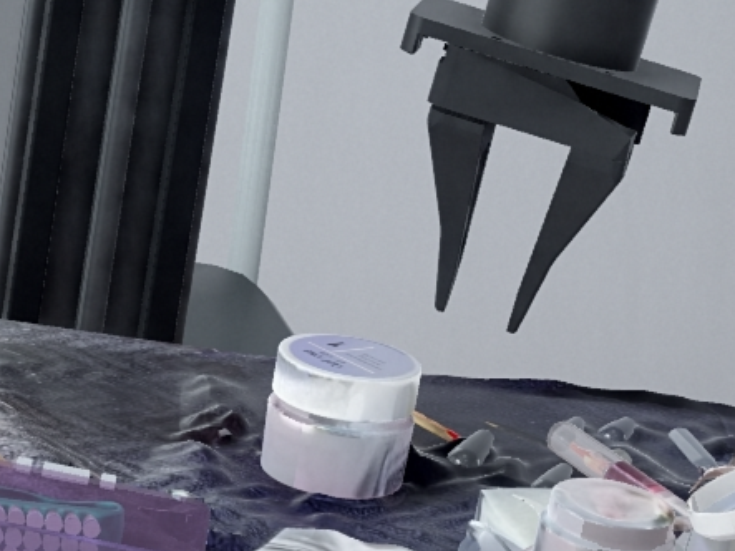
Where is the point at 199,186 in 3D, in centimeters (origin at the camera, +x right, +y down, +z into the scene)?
(-8.2, -4.4, 168.0)

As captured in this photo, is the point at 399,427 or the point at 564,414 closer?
the point at 399,427

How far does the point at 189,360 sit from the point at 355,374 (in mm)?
150

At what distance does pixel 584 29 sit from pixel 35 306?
56.6 centimetres

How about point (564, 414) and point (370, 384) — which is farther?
point (564, 414)

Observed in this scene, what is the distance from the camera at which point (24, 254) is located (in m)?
1.654

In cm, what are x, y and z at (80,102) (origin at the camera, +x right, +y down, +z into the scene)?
(-13.8, -8.3, 165.2)

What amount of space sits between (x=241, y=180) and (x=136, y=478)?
1.229 metres

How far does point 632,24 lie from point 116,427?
240 mm

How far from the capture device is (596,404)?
1.351 meters

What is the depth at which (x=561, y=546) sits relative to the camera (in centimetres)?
98.8

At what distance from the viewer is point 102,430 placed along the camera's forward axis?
4.042 ft

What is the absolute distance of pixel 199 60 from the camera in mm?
1644

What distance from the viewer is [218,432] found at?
1.236 m

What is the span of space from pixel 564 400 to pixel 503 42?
0.234 meters

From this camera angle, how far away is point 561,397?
135.3 cm

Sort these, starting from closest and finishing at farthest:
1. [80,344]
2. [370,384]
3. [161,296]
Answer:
[370,384]
[80,344]
[161,296]

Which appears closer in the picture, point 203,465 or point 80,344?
point 203,465

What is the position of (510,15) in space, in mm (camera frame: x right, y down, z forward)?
(49, -89, 1165)

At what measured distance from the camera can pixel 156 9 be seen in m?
1.647

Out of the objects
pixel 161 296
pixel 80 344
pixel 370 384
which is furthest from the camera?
pixel 161 296

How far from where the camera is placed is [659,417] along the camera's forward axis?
134.7 centimetres

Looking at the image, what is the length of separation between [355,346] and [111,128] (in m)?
0.456
